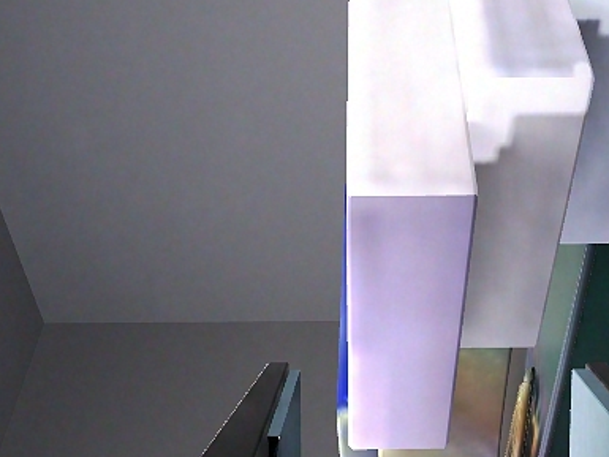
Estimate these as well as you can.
Operator: Let me know the depth of the pack located at (x=410, y=166). No need to be exact.
Robot: The camera sees the pack located at (x=410, y=166) at a depth of 21 centimeters.
Operator: How far does the camera sit from point (x=402, y=400)? No need to be exact.
Robot: Relative to the camera, point (x=402, y=400) sits at a depth of 25 centimeters.
Operator: Is point (x=510, y=143) at less than 10 centimeters from the camera? Return a boolean.
Robot: False
Operator: Length of the straight line joining point (x=464, y=290) and the tan rubber bands located at (x=524, y=392)? No need to be exact.
Robot: The distance of point (x=464, y=290) from the tan rubber bands located at (x=524, y=392) is about 24 centimeters.
Operator: Measure how much further back the tan rubber bands located at (x=524, y=392) is relative to point (x=530, y=106). No need to be exact.
Robot: Measured from the camera, the tan rubber bands located at (x=524, y=392) sit behind point (x=530, y=106) by 22 centimeters.
Operator: Range to point (x=464, y=290)? No need to be exact.
Robot: The range from the camera to point (x=464, y=290) is 22 centimeters.
